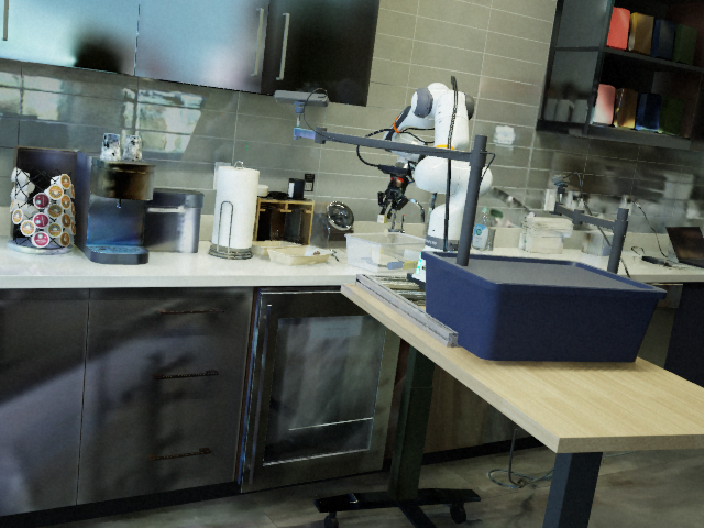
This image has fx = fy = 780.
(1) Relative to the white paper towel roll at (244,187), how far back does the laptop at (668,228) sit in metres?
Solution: About 1.50 metres
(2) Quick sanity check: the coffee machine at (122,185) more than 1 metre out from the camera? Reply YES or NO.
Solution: YES
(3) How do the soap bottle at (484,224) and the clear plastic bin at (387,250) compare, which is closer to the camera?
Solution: The clear plastic bin
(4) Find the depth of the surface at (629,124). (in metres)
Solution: About 3.81 metres
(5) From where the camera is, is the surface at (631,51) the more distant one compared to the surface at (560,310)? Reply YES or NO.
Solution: YES
